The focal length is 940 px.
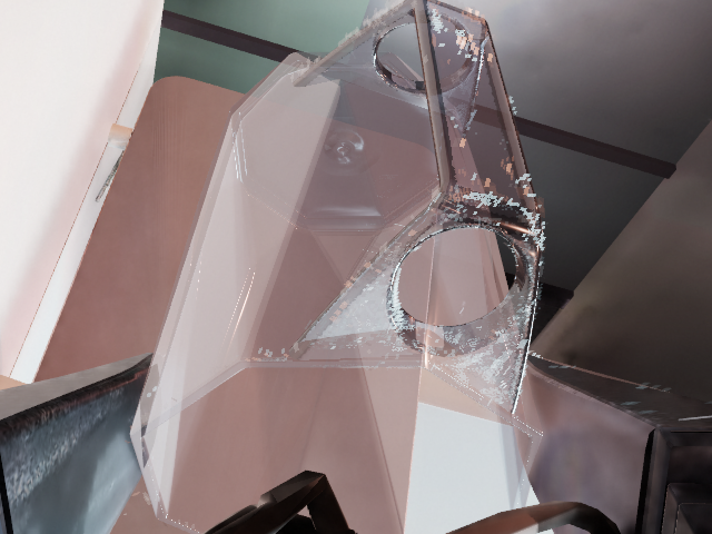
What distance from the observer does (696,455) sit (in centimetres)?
12.5

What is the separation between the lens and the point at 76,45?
683 millimetres

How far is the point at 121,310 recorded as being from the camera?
823 millimetres

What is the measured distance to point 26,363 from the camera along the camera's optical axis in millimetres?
830

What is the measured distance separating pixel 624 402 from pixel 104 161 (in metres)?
0.867

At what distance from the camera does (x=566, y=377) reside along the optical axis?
0.170m

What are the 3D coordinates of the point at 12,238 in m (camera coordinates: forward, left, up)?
(0.652, 0.237, 0.020)

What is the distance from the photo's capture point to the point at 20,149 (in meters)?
0.606

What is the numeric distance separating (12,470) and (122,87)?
33.58 inches

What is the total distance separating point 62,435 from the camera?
0.151 meters

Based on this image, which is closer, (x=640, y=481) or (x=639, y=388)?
(x=640, y=481)

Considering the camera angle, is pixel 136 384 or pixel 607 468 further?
pixel 136 384

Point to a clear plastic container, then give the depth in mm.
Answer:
(329,237), 178 mm

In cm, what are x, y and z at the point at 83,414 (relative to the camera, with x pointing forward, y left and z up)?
(15.8, 4.6, -2.5)

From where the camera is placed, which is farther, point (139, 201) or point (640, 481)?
point (139, 201)

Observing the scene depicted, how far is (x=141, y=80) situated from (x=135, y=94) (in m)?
0.030

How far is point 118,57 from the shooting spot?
0.870 metres

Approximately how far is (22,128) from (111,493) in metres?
0.475
